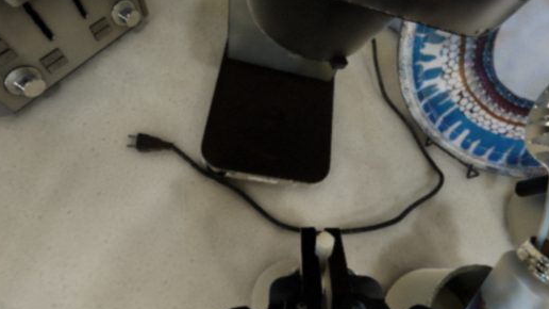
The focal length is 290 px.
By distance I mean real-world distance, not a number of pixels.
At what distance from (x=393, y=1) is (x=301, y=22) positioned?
2.56 inches

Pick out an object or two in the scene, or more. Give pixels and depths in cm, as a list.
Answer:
- black power cord (154, 143): 38.4 cm
- slotted metal pasta spoon (544, 104): 27.2 cm

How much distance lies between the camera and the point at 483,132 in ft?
1.477

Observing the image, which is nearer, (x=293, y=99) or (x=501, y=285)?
(x=501, y=285)

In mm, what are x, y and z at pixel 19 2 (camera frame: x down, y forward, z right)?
(-140, 283, -232)

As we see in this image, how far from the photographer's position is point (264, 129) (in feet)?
1.295

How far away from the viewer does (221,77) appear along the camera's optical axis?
413mm

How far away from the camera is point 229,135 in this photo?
383 millimetres

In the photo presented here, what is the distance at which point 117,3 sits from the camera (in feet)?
1.297

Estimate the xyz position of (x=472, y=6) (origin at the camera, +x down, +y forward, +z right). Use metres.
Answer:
(-0.064, 0.118, 0.087)

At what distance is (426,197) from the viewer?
15.94 inches

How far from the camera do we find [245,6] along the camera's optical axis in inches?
13.40

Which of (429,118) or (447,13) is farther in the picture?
(429,118)

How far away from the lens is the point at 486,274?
31.8 cm

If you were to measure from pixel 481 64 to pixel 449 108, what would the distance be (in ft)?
0.254

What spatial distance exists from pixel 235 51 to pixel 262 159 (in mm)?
161

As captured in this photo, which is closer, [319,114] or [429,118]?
[319,114]

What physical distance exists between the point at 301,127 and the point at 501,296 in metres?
0.290
